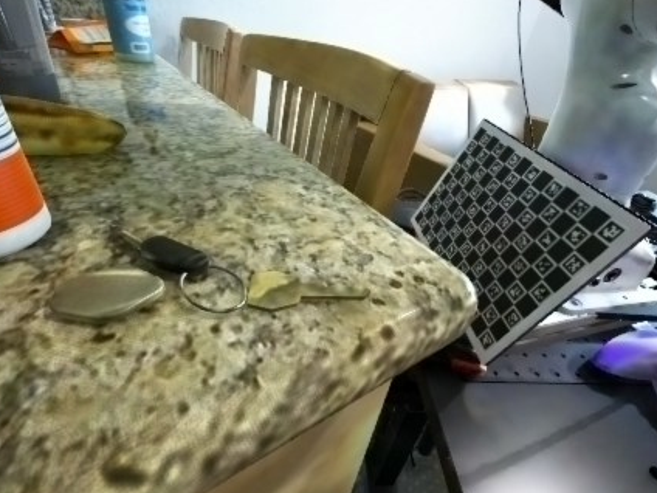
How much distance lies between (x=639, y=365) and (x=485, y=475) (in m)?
0.222

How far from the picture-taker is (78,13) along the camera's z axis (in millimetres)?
836

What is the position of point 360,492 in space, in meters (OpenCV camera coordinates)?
(0.087, 0.678, 0.919)

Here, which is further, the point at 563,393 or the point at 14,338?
the point at 563,393

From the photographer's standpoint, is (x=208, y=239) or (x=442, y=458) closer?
(x=208, y=239)

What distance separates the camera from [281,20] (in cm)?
112.7

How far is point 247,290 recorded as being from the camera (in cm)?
14.2

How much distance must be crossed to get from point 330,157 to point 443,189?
0.198m

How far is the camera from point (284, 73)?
0.528m

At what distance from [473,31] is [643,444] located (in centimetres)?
190.0

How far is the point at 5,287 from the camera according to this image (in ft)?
0.425

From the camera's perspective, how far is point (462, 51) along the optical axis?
5.485 ft

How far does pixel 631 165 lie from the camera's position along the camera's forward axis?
12.81 inches

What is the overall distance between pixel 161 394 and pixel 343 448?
0.198m

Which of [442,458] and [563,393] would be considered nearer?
[442,458]

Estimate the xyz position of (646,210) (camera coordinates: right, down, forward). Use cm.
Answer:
(36.7, -4.3, 37.4)

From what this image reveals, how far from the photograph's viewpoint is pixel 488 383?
36.5 centimetres
